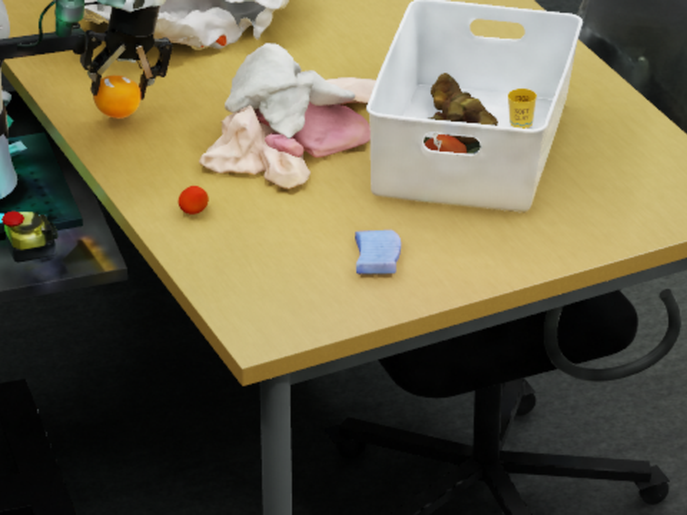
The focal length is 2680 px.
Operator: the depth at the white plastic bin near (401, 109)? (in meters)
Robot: 4.37m.
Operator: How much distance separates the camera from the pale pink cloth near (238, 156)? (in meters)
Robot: 4.24m.
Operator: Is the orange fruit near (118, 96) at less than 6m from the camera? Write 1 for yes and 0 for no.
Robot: 1
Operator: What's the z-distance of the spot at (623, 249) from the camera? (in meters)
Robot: 4.07m.
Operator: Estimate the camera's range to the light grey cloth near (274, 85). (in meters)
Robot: 4.25m.
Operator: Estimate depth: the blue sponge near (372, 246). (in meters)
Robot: 4.05m.
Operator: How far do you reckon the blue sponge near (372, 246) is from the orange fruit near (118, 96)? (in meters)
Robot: 0.54m.
